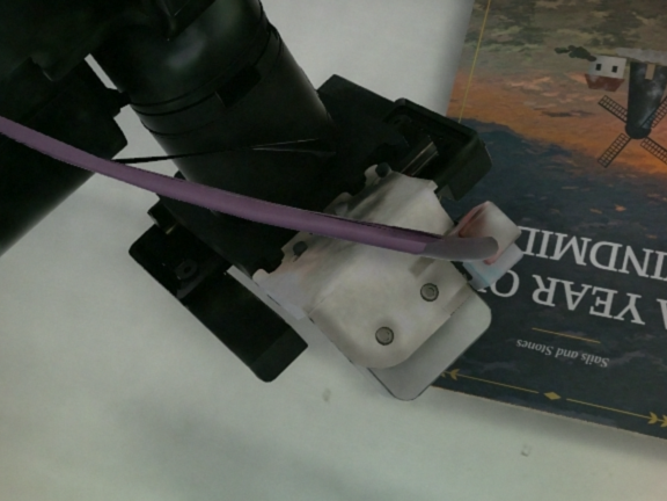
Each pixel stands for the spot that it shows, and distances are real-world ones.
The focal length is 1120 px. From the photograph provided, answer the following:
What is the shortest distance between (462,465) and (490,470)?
1.2 centimetres

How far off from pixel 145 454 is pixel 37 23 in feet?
0.874

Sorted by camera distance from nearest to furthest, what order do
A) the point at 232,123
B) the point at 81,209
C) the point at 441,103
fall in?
the point at 232,123 < the point at 441,103 < the point at 81,209

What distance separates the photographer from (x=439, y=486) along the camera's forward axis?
0.493 meters

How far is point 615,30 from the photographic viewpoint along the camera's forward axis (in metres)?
0.502

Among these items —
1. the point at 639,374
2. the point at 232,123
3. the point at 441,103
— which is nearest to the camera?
the point at 232,123

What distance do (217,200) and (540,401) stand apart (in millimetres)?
222

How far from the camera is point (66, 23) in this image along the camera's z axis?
1.046 feet

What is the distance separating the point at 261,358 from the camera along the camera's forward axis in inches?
15.39

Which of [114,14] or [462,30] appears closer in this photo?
[114,14]

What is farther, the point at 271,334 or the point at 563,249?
the point at 563,249

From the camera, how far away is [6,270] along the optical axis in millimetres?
577

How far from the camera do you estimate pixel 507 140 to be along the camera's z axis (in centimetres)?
50.2

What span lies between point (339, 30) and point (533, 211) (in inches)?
5.70

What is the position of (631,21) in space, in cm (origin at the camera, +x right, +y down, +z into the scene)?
(13.2, -10.1, 50.1)

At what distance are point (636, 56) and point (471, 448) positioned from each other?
0.611 feet

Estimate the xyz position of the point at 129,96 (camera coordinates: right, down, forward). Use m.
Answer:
(-0.067, -0.051, 0.369)

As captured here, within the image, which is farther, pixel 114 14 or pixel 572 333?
pixel 572 333

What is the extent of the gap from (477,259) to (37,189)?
0.135 m

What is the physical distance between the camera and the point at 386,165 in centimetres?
39.0

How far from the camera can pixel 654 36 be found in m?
0.497

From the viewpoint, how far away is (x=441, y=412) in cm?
50.1

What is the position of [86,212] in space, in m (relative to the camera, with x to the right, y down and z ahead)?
(-0.127, -0.019, 0.574)
